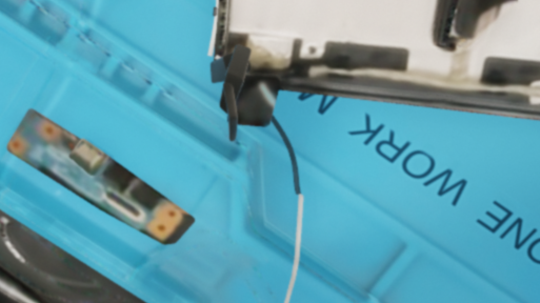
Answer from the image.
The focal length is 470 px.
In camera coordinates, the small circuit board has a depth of 191 mm.
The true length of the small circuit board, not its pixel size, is 80 mm.
